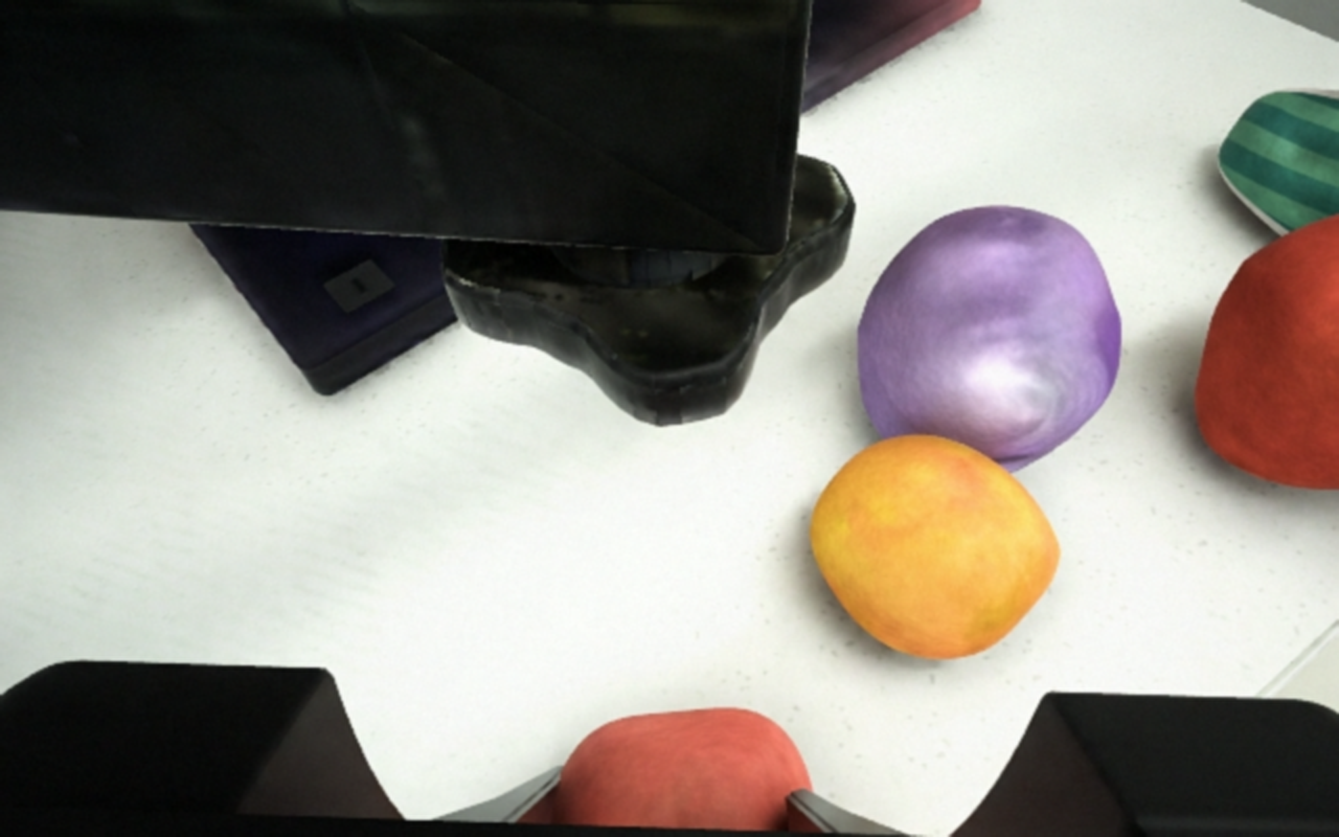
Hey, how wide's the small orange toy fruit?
52 mm or so.
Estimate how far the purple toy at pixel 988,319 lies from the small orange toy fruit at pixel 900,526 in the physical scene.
Roughly 53 mm.
